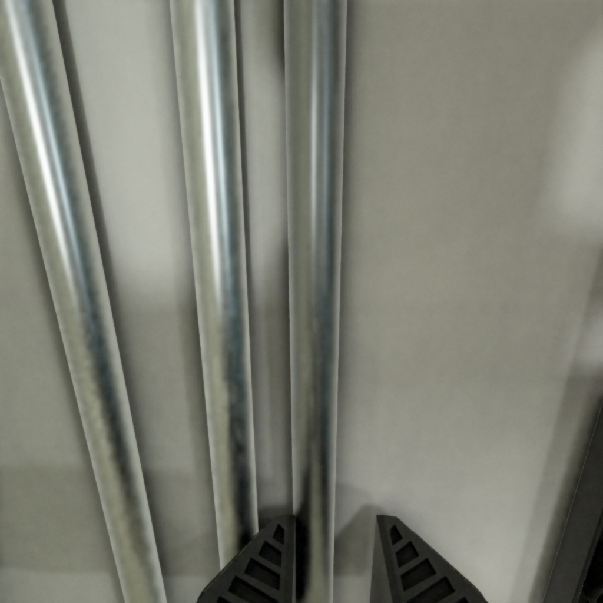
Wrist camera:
The straight-line distance between the silver metal rod seen at (315,247) and the spot at pixel (573,322) is 5.5cm.
The straight-line distance between the spot at pixel (257,185) and the spot at pixel (216,394) is 3.8cm.
The straight-line distance between the spot at pixel (493,254) and the spot at pixel (382,534) is 6.0cm.
The straight-line distance between the spot at pixel (181,13) and the spot at pixel (212,158) is 1.9cm.
The distance between the lens and the silver metal rod seen at (315,247) is 8.3cm.
Of the pair the spot at pixel (181,13) and the spot at pixel (216,394), the one farther out is the spot at pixel (216,394).
The spot at pixel (573,322) has a depth from the camera of 10.0cm.
